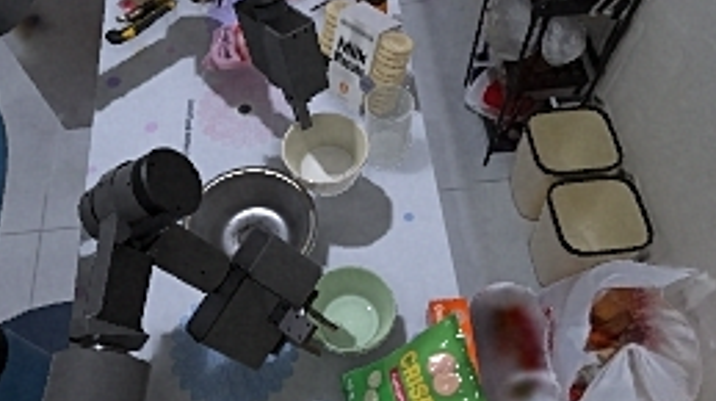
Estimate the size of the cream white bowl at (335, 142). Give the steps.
Actual size ≈ 11.1 cm
Opposite edges: (298, 179), (356, 122)
Apparent size = √((356 − 298)² + (179 − 122)²) = 81 px
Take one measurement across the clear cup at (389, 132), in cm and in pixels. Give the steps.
Actual size ≈ 12.1 cm
Opposite edges: (389, 85), (389, 168)
Apparent size = 168 − 85 = 83 px
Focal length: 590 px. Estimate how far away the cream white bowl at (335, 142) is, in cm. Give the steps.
Depth = focal length × actual size / apparent size = 590 × 11.1 / 81 = 80.9 cm
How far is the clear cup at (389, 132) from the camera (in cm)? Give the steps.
Depth = focal length × actual size / apparent size = 590 × 12.1 / 83 = 86.0 cm
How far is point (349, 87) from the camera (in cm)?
94.7
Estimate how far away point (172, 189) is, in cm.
47.2
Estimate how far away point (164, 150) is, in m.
0.474
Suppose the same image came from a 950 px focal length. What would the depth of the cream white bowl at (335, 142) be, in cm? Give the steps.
Depth = focal length × actual size / apparent size = 950 × 11.1 / 81 = 130.2 cm
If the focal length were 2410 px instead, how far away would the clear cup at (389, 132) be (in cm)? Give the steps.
Depth = focal length × actual size / apparent size = 2410 × 12.1 / 83 = 351.3 cm
